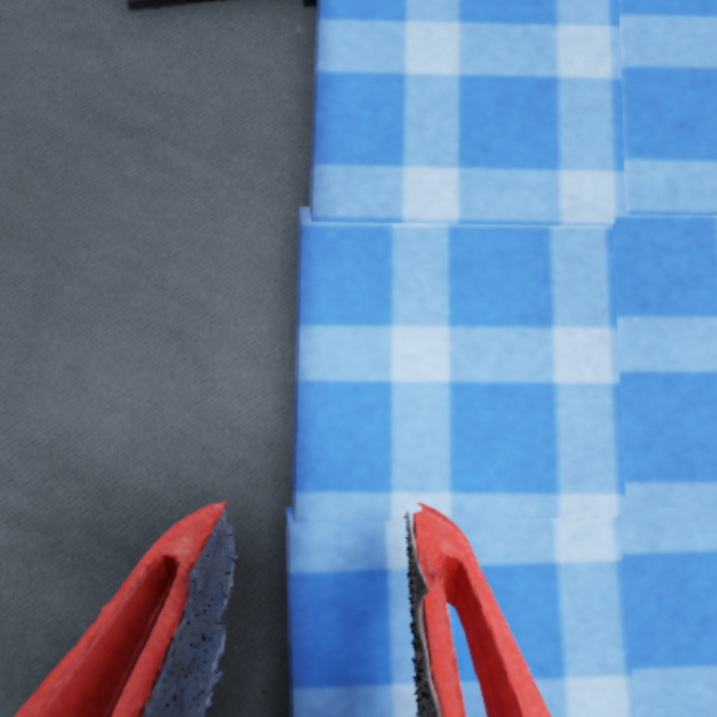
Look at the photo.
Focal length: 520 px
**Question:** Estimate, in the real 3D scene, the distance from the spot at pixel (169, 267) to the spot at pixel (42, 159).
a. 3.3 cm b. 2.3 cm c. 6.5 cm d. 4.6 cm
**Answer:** d. 4.6 cm

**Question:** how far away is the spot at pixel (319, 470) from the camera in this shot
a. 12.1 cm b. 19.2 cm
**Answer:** a. 12.1 cm

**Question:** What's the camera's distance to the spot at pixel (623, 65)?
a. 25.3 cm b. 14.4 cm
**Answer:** b. 14.4 cm

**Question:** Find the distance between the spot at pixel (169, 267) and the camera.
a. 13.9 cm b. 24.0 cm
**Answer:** a. 13.9 cm

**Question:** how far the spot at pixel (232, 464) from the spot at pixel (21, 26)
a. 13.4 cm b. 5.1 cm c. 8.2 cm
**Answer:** a. 13.4 cm

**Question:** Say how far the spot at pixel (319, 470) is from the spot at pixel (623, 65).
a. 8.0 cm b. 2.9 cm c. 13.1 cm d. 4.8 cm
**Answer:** c. 13.1 cm

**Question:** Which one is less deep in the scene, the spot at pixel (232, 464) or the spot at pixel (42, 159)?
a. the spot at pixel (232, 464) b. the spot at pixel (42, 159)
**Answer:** a. the spot at pixel (232, 464)

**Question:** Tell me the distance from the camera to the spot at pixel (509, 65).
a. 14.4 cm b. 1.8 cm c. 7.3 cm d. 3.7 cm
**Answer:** a. 14.4 cm

